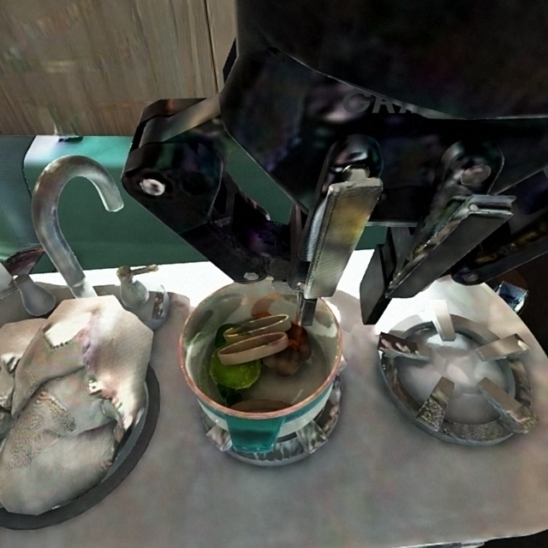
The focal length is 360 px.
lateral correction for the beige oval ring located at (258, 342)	left
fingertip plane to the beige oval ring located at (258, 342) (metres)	0.127
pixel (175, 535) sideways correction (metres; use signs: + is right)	-0.101
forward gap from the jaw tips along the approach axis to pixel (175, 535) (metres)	0.166
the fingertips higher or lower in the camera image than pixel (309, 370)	higher
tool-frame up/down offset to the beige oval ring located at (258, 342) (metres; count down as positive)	-0.029
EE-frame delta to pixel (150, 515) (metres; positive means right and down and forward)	(-0.122, +0.092, +0.170)
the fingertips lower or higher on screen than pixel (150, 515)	higher
